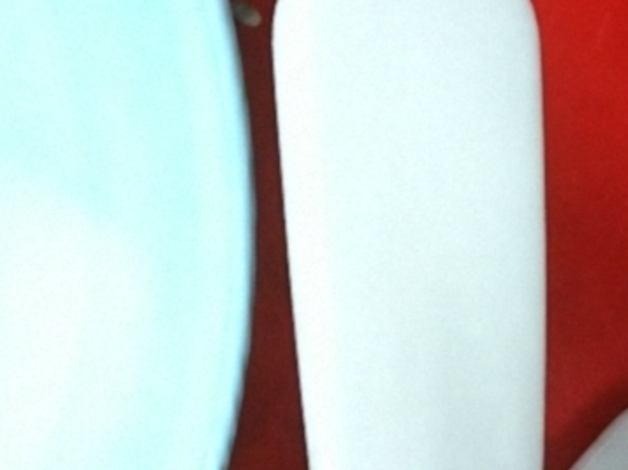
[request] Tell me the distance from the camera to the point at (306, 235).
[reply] 8.3 centimeters
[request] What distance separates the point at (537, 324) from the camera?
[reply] 8.6 centimeters
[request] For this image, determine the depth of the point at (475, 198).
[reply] 8.4 centimeters
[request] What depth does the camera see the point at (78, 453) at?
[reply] 12.7 centimeters
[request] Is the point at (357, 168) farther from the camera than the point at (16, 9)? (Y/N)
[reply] N
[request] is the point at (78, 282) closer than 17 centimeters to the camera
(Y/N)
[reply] Y
